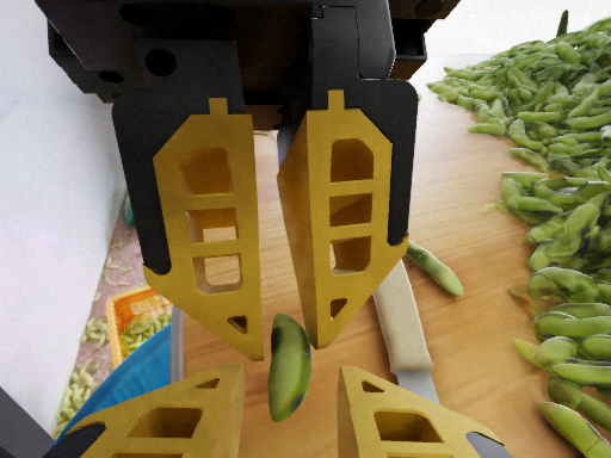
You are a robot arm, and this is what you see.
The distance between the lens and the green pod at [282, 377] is 8 cm.
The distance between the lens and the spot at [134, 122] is 7 cm.
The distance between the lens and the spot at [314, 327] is 9 cm.
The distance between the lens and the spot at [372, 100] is 8 cm.
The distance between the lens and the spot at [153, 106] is 7 cm.
